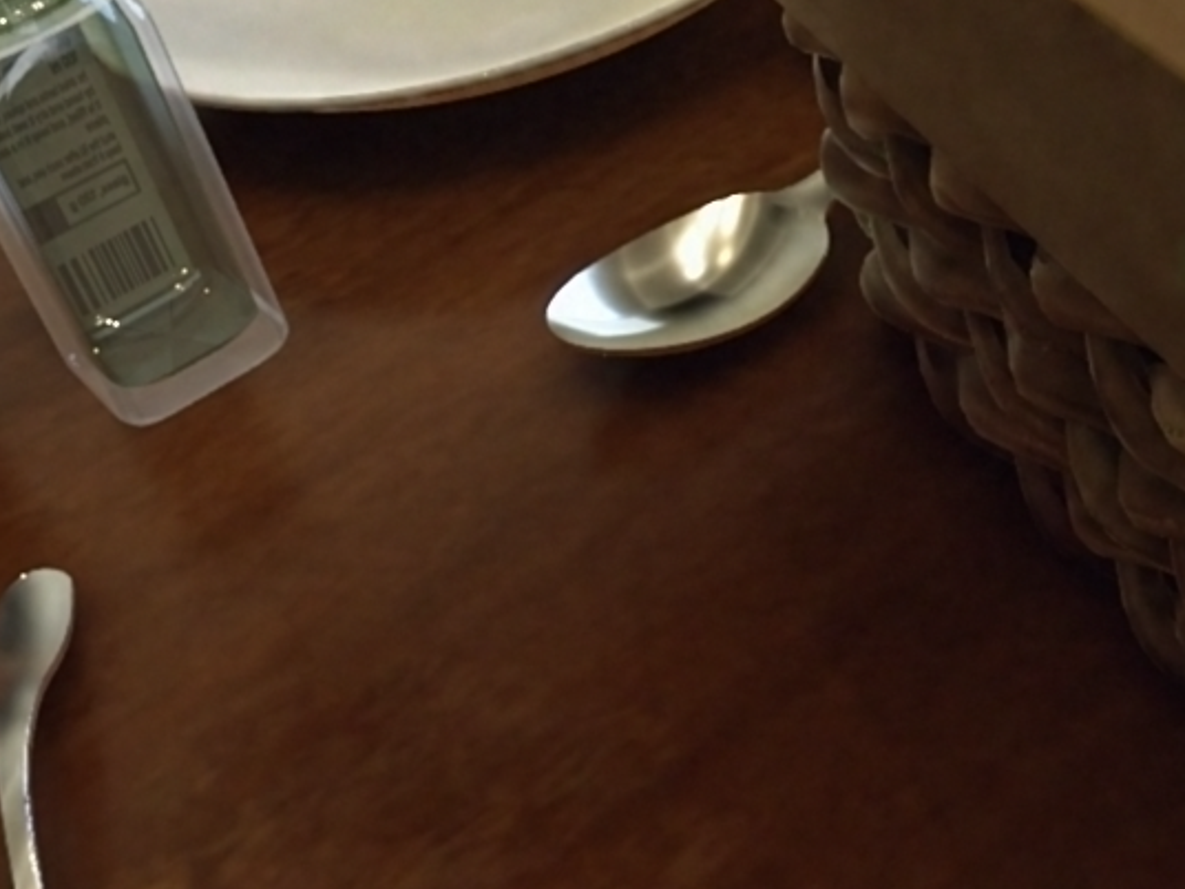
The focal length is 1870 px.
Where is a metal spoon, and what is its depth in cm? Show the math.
Location: (655, 312)
Edges: (554, 338), (826, 229)
Size in the image = sqrt((826 - 554)^2 + (338 - 229)^2) = 293 px
Real size ≈ 6.0 cm
Depth = focal length * real size / size in the image = 1870 * 6.0 / 293 = 38.3 cm
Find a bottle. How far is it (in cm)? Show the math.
Location: (65, 133)
Edges: (29, 44), (216, 386)
Size in the image = sqrt((216 - 29)^2 + (386 - 44)^2) = 390 px
Real size ≈ 7.9 cm
Depth = focal length * real size / size in the image = 1870 * 7.9 / 390 = 37.9 cm
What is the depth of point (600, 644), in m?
0.32
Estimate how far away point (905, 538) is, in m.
0.32
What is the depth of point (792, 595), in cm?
31.3
